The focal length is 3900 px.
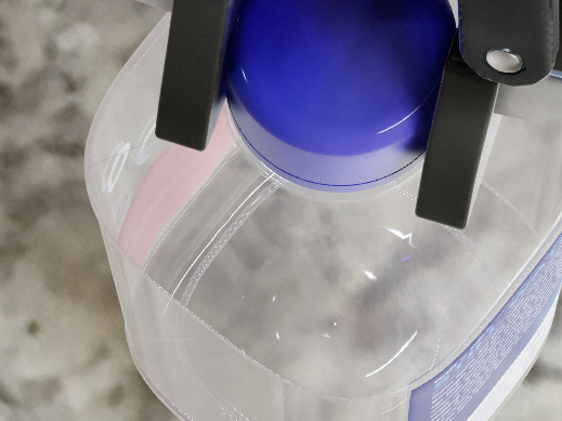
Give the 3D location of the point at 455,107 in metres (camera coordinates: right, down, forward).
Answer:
(0.022, -0.013, 0.496)

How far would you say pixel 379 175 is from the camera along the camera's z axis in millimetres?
518

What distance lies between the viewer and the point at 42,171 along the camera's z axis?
2.329 ft

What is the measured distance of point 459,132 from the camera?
500 mm

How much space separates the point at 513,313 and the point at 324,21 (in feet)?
0.292

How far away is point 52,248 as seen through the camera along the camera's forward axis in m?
0.707

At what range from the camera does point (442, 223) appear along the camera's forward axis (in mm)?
518

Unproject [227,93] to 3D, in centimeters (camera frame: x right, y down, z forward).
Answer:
(-0.7, -1.6, 51.9)

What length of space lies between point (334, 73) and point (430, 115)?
0.014 meters

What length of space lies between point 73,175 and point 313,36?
8.21 inches

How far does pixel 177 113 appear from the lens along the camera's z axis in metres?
0.516

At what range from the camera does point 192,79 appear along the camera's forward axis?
20.02 inches

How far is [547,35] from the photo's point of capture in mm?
474

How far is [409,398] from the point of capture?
1.847ft

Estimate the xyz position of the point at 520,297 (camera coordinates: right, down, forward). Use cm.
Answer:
(3.5, 1.3, 57.3)
